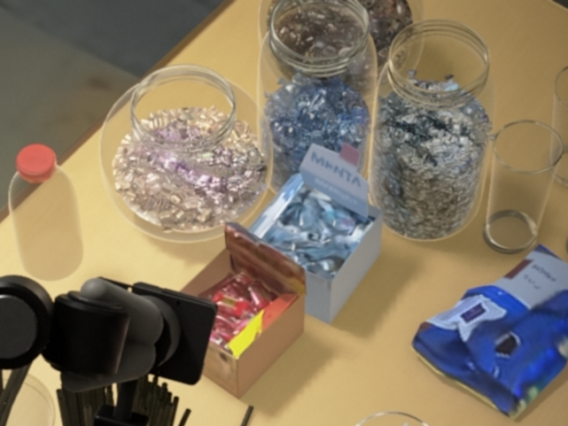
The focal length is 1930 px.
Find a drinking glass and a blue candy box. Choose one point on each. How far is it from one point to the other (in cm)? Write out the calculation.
Drinking glass: pixel (517, 205), depth: about 197.8 cm
Blue candy box: pixel (316, 174), depth: about 199.8 cm
Offset across the image: about 20.7 cm
Depth offset = 199.8 - 197.8 = 2.0 cm
Total distance = sqrt(offset across the image^2 + depth offset^2) = sqrt(20.7^2 + 2.0^2) = 20.8 cm
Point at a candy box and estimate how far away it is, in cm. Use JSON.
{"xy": [252, 349], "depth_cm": 192.5}
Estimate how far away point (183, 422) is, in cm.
178.0
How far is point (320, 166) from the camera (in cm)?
199.1
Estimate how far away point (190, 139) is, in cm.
208.2
